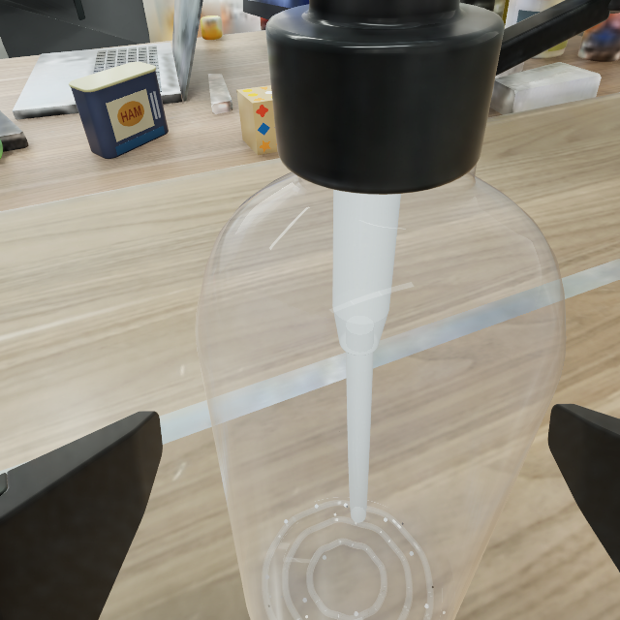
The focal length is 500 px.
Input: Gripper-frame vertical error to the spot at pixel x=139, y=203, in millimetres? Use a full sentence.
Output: The up/down move of the end effector in its own frame that lines it up with the spot at pixel x=139, y=203 is 32 millimetres up.
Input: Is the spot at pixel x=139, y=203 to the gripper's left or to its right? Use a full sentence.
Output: With the gripper as reference, the spot at pixel x=139, y=203 sits to the left.
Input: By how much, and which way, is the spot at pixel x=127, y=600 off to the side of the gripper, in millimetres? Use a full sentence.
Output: The lateral offset of the spot at pixel x=127, y=600 from the gripper fingertips is 73 millimetres to the left.
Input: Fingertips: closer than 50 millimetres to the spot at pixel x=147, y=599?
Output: no
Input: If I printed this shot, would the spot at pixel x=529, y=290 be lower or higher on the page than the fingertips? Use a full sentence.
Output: The spot at pixel x=529, y=290 is higher in the shot.
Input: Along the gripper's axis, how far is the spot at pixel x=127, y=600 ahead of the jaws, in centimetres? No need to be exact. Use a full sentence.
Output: Along the gripper's pointing direction, the spot at pixel x=127, y=600 lies ahead of the fingertips by 4 centimetres.
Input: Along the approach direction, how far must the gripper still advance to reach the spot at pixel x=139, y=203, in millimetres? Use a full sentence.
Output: The gripper's remaining advance to be level with the spot at pixel x=139, y=203 is 307 millimetres.
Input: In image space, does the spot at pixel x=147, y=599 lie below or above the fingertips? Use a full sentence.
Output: In the picture, the spot at pixel x=147, y=599 is below the fingertips.
